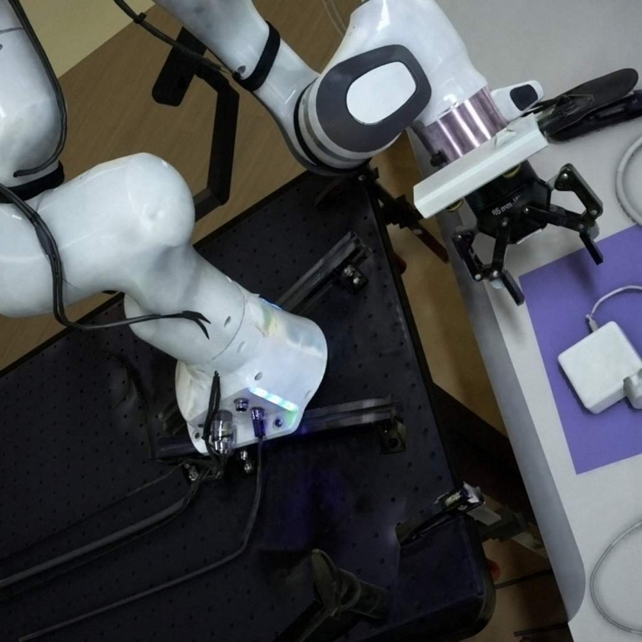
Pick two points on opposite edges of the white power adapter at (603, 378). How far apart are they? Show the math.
Actual size ≈ 7.4 cm
Edge pixels: (578, 395), (639, 356)
Size in the image = sqrt((639 - 578)^2 + (395 - 356)^2) = 72 px
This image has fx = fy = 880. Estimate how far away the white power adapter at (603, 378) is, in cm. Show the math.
Depth = focal length * actual size / size in the image = 880 * 7.4 / 72 = 90.4 cm
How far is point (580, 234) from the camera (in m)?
0.895
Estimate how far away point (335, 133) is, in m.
0.827
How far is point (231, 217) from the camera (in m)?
2.583
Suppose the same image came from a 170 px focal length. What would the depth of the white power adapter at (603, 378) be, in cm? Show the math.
Depth = focal length * actual size / size in the image = 170 * 7.4 / 72 = 17.5 cm
